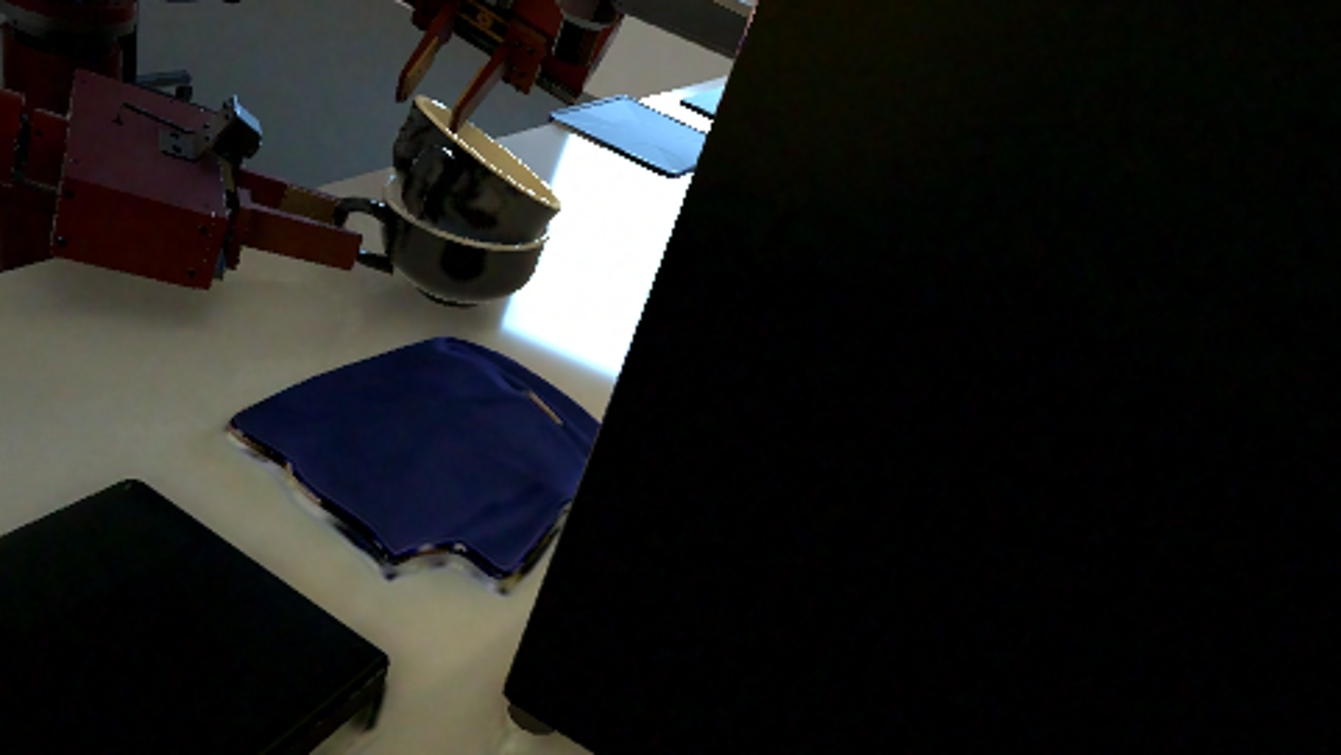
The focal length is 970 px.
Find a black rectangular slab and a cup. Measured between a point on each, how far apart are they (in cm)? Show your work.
Black rectangular slab: pixel (163, 695), depth ≈ 32.1 cm
Cup: pixel (478, 196), depth ≈ 54.7 cm
Offset across the image ≈ 25.0 cm
Depth offset = 54.7 − 32.1 = 22.6 cm
Total distance = √(offset across the image² + depth offset²) = √(25.0² + 22.6²) = 33.7 cm
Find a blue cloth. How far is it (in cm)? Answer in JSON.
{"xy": [461, 463], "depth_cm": 47.9}
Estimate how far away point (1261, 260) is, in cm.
20.4
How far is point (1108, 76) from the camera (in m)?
0.201
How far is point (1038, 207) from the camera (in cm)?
21.7
